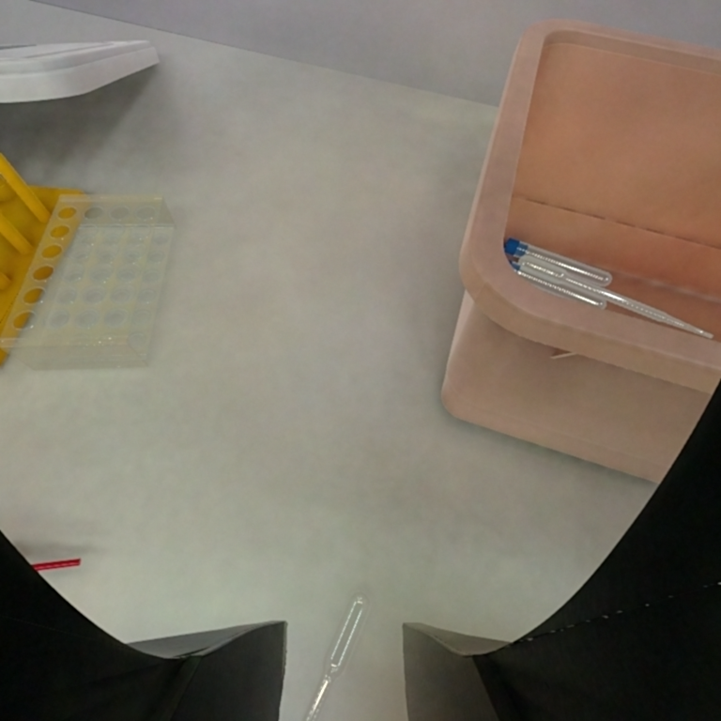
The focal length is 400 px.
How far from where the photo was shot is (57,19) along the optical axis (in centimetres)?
47.5

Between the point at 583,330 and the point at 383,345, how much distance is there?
0.17m

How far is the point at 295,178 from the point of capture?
1.193ft

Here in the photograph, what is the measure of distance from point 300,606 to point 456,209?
0.33 m

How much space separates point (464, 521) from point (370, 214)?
25.6 cm

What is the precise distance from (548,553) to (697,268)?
0.809 ft

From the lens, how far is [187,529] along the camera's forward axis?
8.70 inches

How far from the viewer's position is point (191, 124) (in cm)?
39.3

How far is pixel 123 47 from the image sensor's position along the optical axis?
32.9 cm

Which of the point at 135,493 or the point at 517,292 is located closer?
the point at 517,292

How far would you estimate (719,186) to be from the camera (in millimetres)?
256

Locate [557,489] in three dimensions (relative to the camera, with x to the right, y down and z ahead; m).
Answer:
(0.121, 0.079, 0.243)

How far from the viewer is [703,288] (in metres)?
0.31

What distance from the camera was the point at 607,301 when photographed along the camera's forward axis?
0.31 meters

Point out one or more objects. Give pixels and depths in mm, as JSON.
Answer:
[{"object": "clear test tube", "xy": [600, 279], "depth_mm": 307}, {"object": "clear pipette", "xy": [344, 637], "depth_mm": 191}, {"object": "clear plastic tube rack", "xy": [104, 219], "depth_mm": 283}, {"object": "flat white bin lid", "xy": [48, 77], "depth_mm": 222}]

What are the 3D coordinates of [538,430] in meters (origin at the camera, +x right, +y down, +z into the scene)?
(0.102, 0.040, 0.227)

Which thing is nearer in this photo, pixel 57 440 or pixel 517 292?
pixel 517 292
